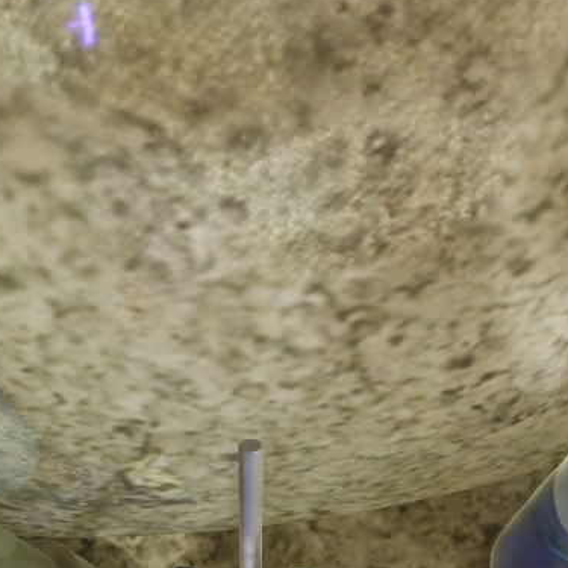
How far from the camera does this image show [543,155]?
12.6 centimetres

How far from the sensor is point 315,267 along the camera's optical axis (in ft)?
0.479

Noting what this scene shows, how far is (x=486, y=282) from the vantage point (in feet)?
0.527

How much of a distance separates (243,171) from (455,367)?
0.387ft

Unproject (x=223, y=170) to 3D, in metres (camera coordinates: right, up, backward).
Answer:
(-0.013, 0.025, -0.119)

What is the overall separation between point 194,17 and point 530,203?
99 millimetres

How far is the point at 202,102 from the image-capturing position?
0.106 metres

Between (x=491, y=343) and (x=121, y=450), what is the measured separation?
0.150 m

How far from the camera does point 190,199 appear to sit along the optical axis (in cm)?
12.4

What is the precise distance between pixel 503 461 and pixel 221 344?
0.201 meters

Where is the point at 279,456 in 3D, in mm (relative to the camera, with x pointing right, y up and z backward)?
(-2, -75, -232)

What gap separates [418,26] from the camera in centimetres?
9.8

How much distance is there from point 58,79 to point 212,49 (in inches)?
1.24

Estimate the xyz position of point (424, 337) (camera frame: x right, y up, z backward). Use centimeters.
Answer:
(4.6, -1.8, -17.7)

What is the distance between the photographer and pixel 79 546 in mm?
302

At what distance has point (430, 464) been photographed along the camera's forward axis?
0.872ft

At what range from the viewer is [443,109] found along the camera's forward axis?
114 millimetres

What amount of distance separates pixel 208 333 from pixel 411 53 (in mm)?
98
